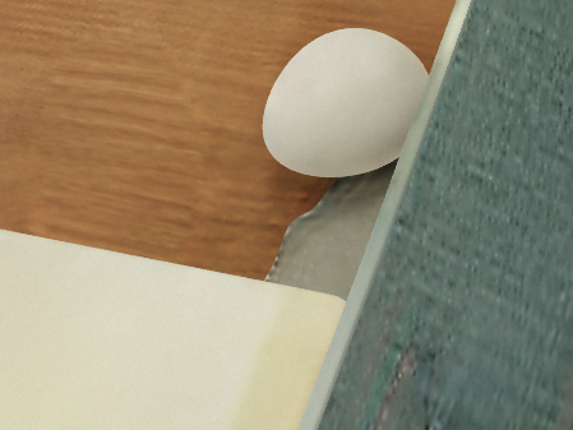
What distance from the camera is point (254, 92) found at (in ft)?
3.360

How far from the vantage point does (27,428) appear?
2.855 feet

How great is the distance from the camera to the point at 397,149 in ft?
3.165

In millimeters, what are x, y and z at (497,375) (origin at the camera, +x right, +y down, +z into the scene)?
(59, 45, 870)

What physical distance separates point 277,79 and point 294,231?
49 mm

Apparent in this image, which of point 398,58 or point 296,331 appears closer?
point 296,331

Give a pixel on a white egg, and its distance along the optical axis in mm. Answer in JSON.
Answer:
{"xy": [338, 111], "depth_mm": 956}

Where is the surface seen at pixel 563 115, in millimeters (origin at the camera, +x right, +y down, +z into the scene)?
(79, -28, 885)

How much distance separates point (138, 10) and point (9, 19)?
5.3 cm

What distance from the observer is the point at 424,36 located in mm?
1003

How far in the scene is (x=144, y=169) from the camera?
1031mm

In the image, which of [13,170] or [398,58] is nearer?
[398,58]

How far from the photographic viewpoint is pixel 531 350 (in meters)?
0.884

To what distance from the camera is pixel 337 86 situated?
3.141ft

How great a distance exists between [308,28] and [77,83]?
8.8 cm

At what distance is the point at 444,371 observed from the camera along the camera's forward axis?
84.8 centimetres

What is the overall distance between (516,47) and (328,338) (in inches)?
3.87
